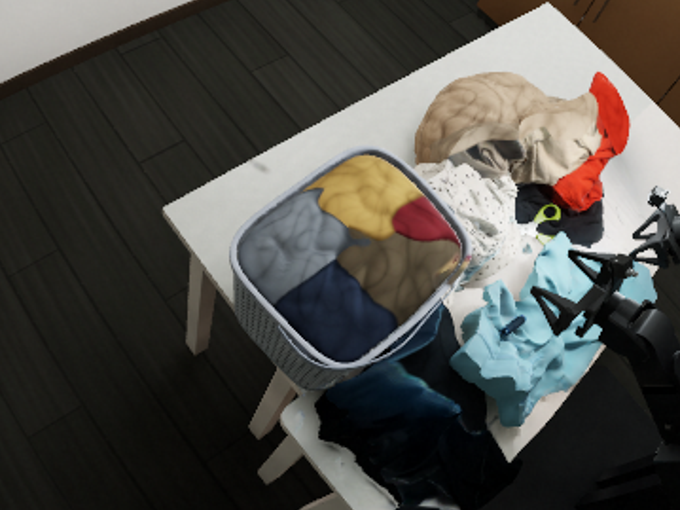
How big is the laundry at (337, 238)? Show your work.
Physical size: about 24.5 cm
Edge pixels: (298, 193), (407, 320)
Size in pixels = sqrt((407 - 298)^2 + (320 - 193)^2) = 167 px
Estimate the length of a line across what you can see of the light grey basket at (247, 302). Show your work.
Physical size: about 37.6 cm
Edge pixels: (257, 346), (428, 186)
Size in pixels = sqrt((428 - 257)^2 + (346 - 186)^2) = 234 px
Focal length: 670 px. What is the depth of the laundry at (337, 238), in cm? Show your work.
Distance from the camera = focal length * physical size / size in pixels = 670 * 24.5 / 167 = 98.3 cm
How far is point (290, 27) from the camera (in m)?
2.550
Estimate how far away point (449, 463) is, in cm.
100.4
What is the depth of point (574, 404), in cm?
163.5
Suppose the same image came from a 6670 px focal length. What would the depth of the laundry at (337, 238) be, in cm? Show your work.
Distance from the camera = focal length * physical size / size in pixels = 6670 * 24.5 / 167 = 978.5 cm
